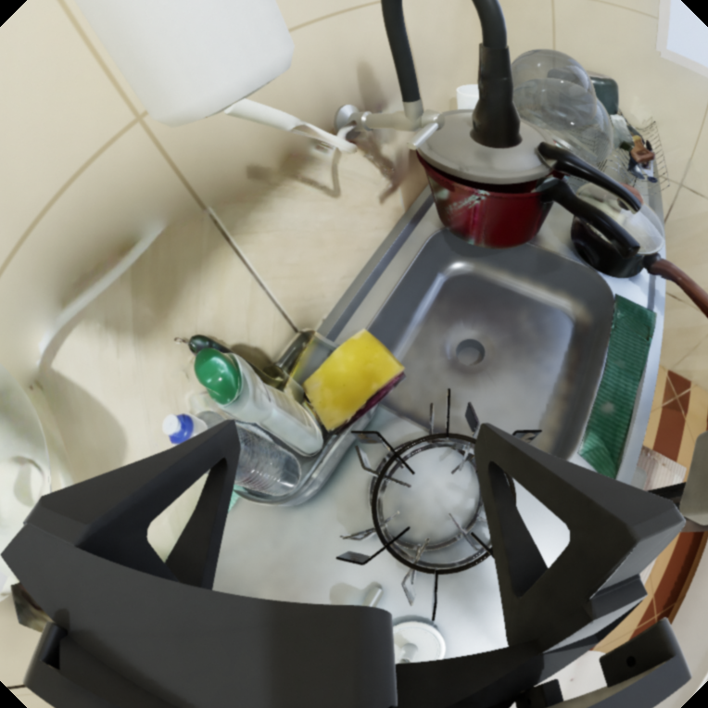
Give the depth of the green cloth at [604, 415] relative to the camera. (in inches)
14.6

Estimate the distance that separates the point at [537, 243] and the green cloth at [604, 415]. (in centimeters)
33.5

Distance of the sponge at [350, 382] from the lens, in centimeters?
40.8

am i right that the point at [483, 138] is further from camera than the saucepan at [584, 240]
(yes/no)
No.

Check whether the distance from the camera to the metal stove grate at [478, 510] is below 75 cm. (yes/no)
Yes.

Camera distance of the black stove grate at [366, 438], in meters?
0.337

